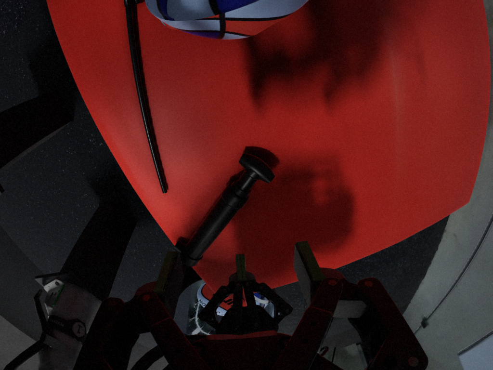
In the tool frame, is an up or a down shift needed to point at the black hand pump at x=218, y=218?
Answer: down
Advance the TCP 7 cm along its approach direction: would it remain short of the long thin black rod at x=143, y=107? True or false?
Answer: True.
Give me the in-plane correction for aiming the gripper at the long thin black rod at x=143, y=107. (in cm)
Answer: left 10.8 / up 10.3
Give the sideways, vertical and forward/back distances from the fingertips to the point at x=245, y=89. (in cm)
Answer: right 1.5 / up 11.8 / forward 14.3
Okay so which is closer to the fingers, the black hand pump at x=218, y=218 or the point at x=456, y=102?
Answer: black hand pump at x=218, y=218
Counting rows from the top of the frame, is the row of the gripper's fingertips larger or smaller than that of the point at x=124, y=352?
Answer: Smaller.
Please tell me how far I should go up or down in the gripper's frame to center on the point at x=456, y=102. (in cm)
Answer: up 14.8
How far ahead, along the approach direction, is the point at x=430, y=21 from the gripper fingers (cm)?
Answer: 11.6
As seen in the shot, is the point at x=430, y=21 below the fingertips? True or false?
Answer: False.
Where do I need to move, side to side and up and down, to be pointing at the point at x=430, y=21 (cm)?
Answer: right 29.3 / up 26.3
